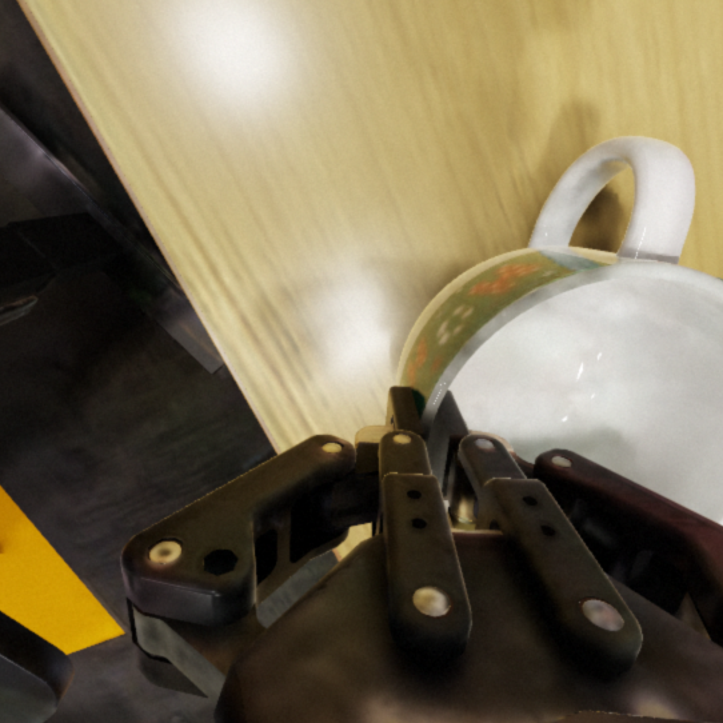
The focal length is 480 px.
What's the depth to the point at <591, 622>? approx. 2.8 inches
Need to know the nearer one: the point at <451, 647> or the point at <502, 171>. the point at <451, 647>
Out of the point at <692, 498> and the point at <582, 343>, which is closer in? the point at <692, 498>
what depth is the point at <570, 228> at approx. 7.9 inches
The point at <331, 371> is how far from the camera? approx. 9.5 inches
